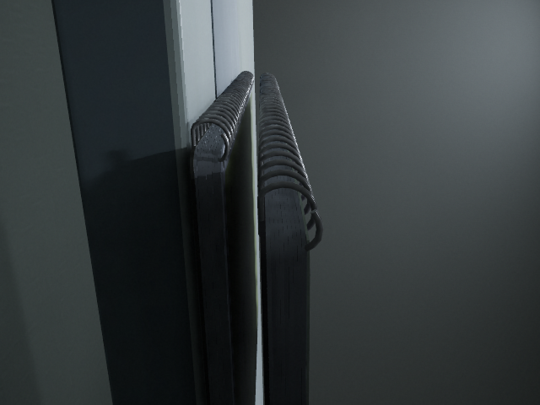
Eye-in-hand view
From this vantage point, how far off is the spot at pixel (19, 8)? (in cm) Answer: 147.2 centimetres
Okay, the spot at pixel (18, 229) versus the spot at pixel (140, 203): which one's closer to the camera? Answer: The spot at pixel (140, 203)
Where along the depth axis is the spot at pixel (140, 395), counting from the camera? (in cm) Answer: 15.8 centimetres
Could you estimate how far the spot at pixel (52, 362) is from the camera? (in cm) Answer: 164.8 centimetres
